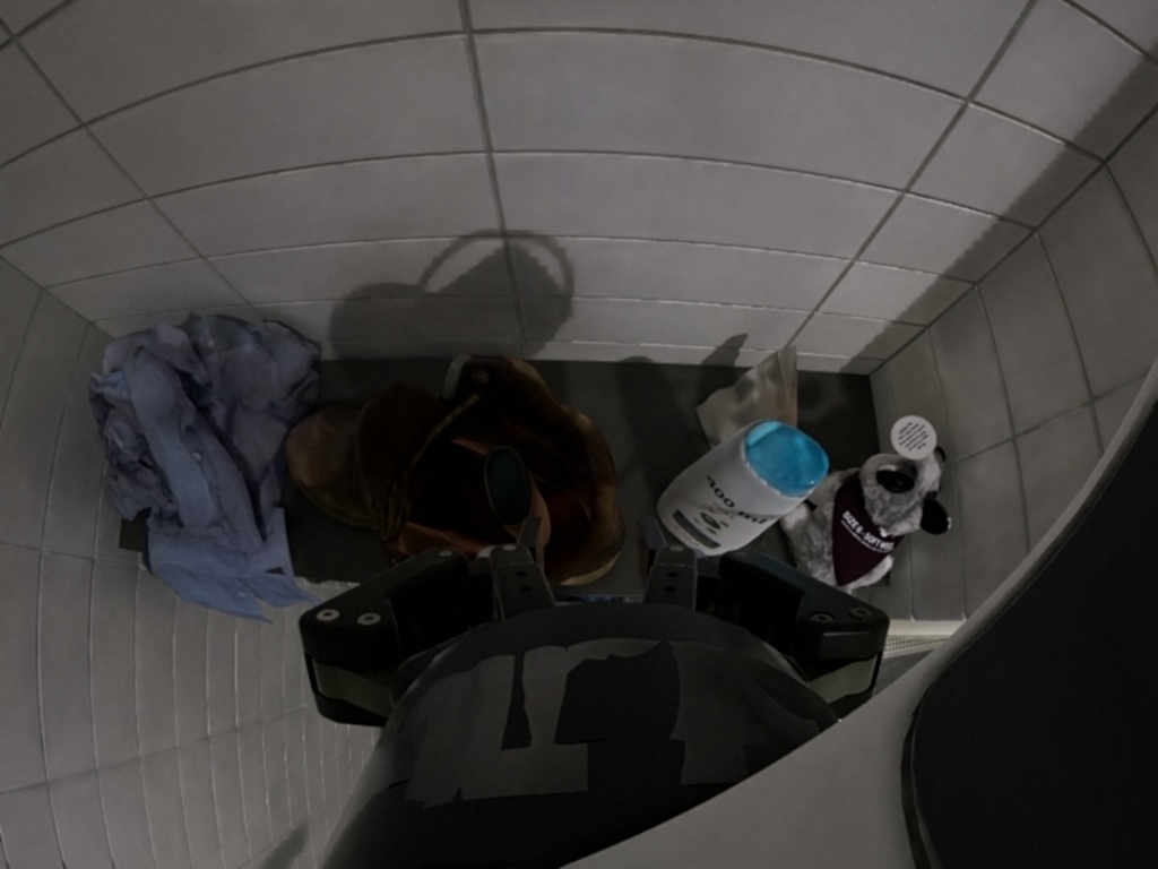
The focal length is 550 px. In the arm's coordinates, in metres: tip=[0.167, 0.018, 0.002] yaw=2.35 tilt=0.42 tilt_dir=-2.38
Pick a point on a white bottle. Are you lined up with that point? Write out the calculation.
White bottle: pixel (711, 491)
Spot straight below the gripper: (586, 555)
Offset right in the image ≈ 0.073 m
Offset up in the image ≈ 0.037 m
Image right, in the arm's axes = (cos(yaw), sin(yaw)) = (cos(2.35), sin(2.35)) = (-0.703, 0.711)
Image up, in the arm's axes = (-sin(yaw), cos(yaw)) = (-0.711, -0.703)
Move = offset right × image right + offset up × image up = 0.073 × (-0.703, 0.711) + 0.037 × (-0.711, -0.703) = (-0.078, 0.026) m
New position = tip + move = (0.167, 0.018) + (-0.078, 0.026) = (0.089, 0.044) m
Distance to move = √((-0.078)² + 0.026²) = 0.082 m
Lined up (within 0.02 m)? 0.082 ≥ 0.02, so no
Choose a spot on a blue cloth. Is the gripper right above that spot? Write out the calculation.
Blue cloth: pixel (208, 435)
Spot straight below the gripper: (586, 555)
Offset right in the image ≈ -0.299 m
Offset up in the image ≈ 0.084 m
Image right, in the arm's axes = (cos(yaw), sin(yaw)) = (cos(2.35), sin(2.35)) = (-0.703, 0.711)
Image up, in the arm's axes = (-sin(yaw), cos(yaw)) = (-0.711, -0.703)
Move = offset right × image right + offset up × image up = -0.299 × (-0.703, 0.711) + 0.084 × (-0.711, -0.703) = (0.150, -0.272) m
New position = tip + move = (0.167, 0.018) + (0.150, -0.272) = (0.317, -0.254) m
Distance to move = √(0.150² + (-0.272)²) = 0.311 m
Lined up (within 0.02 m)? 0.311 ≥ 0.02, so no
